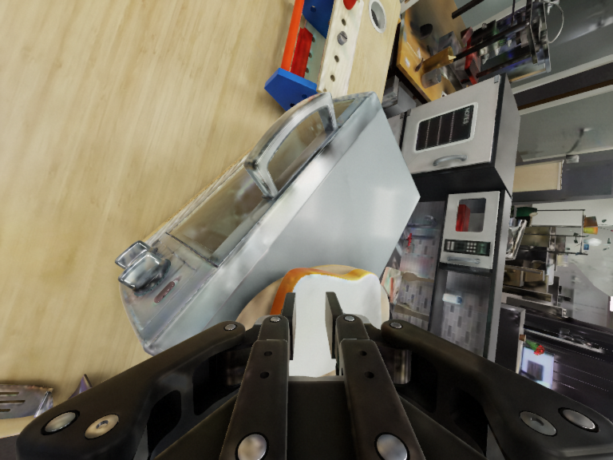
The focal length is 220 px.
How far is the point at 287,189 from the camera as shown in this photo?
0.218 m

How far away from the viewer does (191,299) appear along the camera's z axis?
0.551 feet

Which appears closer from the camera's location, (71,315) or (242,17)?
(71,315)

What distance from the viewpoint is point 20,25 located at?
0.264 metres

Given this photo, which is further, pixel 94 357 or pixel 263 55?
pixel 263 55

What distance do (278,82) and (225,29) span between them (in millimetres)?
144

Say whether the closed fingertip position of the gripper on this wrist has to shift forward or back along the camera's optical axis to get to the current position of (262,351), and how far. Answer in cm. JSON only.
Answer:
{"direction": "back", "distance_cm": 7.4}

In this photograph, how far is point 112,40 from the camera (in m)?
0.314

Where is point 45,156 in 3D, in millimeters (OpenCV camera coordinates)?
(-341, -95, 280)

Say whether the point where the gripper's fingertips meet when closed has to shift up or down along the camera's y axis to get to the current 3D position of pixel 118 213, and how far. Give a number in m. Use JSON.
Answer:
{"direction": "up", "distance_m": 0.075}

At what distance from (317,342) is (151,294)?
15.4 cm

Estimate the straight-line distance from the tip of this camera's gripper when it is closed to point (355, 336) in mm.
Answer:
62

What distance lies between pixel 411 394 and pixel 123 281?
0.758ft

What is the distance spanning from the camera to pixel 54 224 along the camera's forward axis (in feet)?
0.945

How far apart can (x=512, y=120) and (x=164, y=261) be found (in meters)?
1.065

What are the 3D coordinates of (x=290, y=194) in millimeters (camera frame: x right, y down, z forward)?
(-16, -36, 218)

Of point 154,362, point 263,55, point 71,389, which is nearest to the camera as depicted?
point 154,362

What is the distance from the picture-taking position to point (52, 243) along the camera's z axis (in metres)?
0.288

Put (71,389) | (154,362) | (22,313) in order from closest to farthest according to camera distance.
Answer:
(154,362), (22,313), (71,389)

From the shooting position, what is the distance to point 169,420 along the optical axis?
69 mm

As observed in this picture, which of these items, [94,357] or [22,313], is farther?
[94,357]

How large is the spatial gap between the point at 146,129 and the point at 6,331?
0.318 meters

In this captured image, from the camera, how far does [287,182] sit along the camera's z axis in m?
0.223

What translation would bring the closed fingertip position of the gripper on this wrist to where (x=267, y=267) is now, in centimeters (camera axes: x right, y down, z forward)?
(-4.0, -1.5, 6.5)

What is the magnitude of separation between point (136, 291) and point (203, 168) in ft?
0.863

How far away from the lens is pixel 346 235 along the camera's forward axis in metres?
0.272

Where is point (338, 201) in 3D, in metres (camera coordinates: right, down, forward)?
(0.038, -0.034, 0.261)
